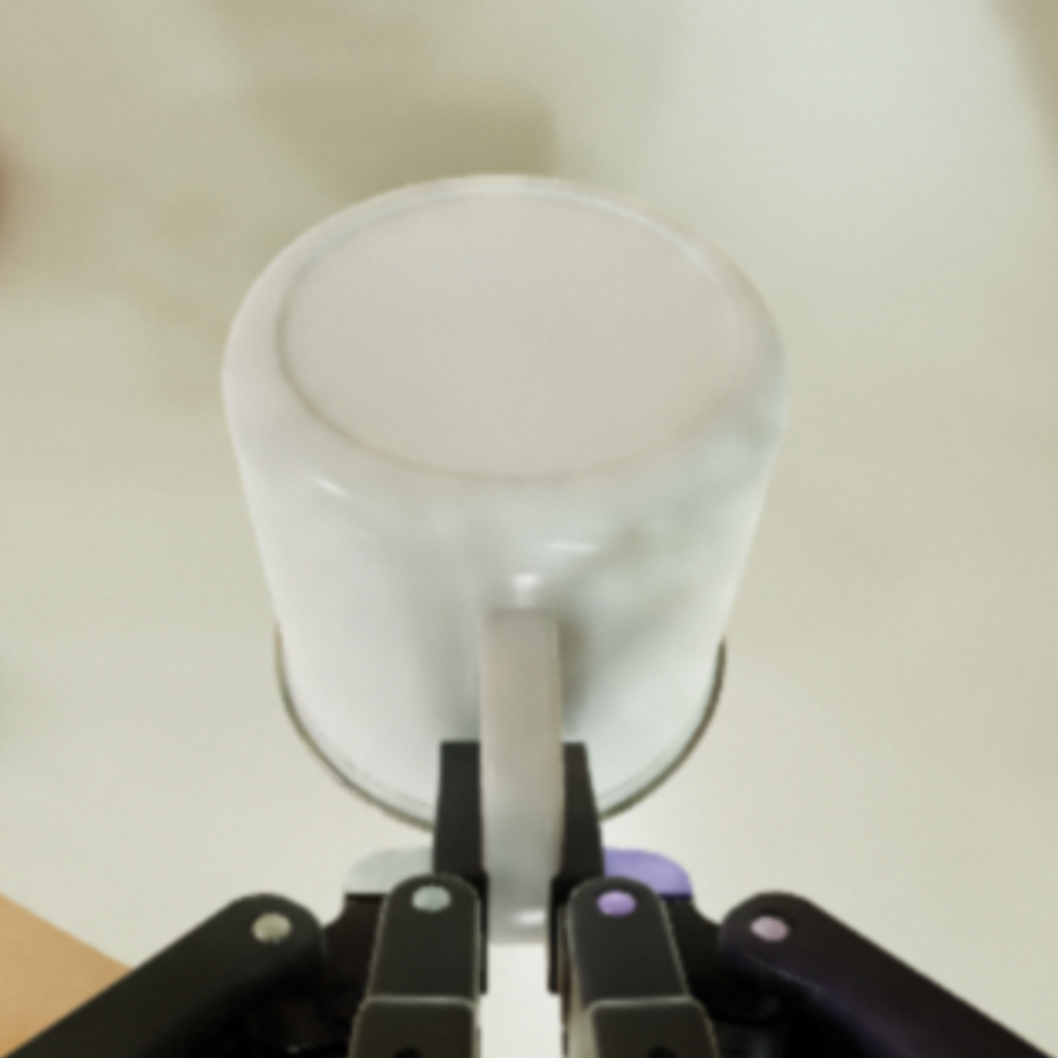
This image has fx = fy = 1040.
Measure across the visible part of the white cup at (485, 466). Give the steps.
Real size ~ 12.2 cm
Edges: (399, 822), (556, 178)
Size in the image = sqrt((556 - 399)**2 + (822 - 178)**2) = 663 px
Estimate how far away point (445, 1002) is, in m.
0.10
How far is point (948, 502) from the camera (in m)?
0.28
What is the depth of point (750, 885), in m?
0.44
